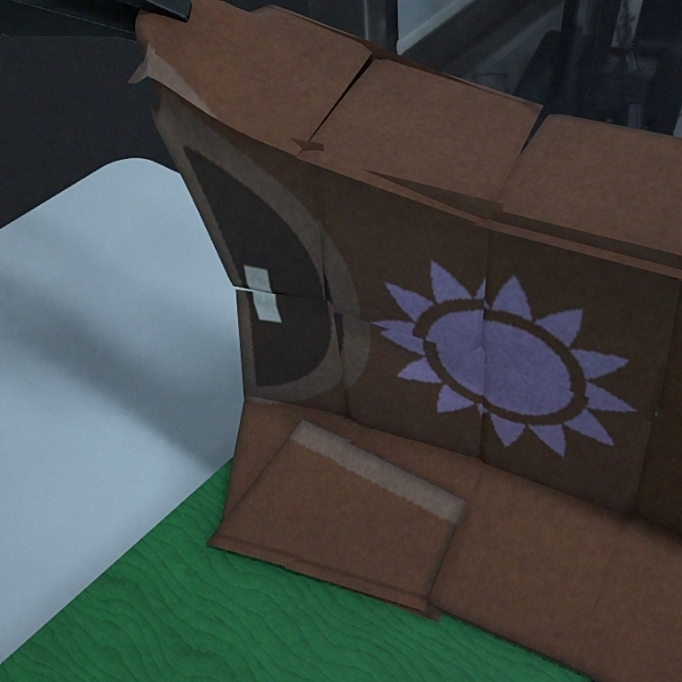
Is point column 297, row 432 at a shallower depth than point column 497, row 647? True or false?
false
distance camera point column 439, row 584
Answer in millimeters. Leave out the unit.
398
Say which is more distant from the camera: point column 385, row 269 or point column 220, row 557.
point column 220, row 557
Estimate the distance from the camera to point column 475, row 424. Answer in millimeters. Leave out the unit.
408
